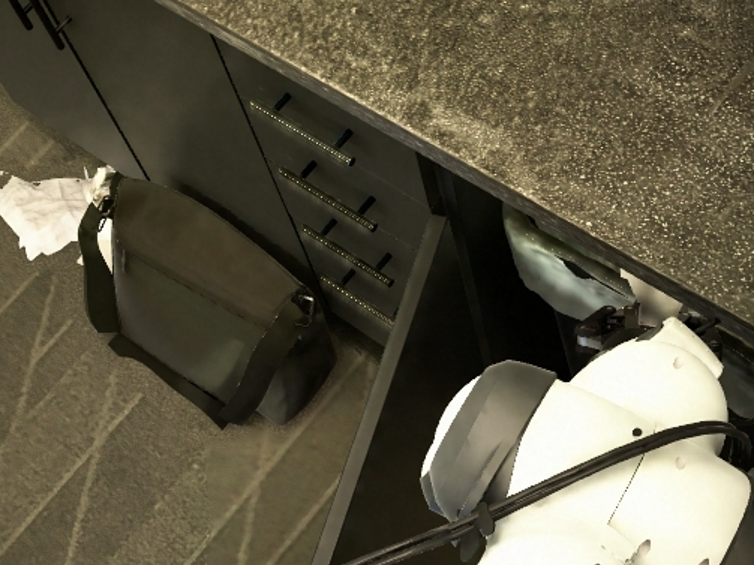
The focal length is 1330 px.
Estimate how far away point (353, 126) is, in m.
1.472
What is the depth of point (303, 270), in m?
2.064
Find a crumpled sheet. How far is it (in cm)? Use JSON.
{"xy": [20, 201], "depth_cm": 251.6}
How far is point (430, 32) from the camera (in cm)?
139.2
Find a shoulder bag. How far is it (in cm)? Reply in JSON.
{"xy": [242, 297], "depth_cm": 203.3}
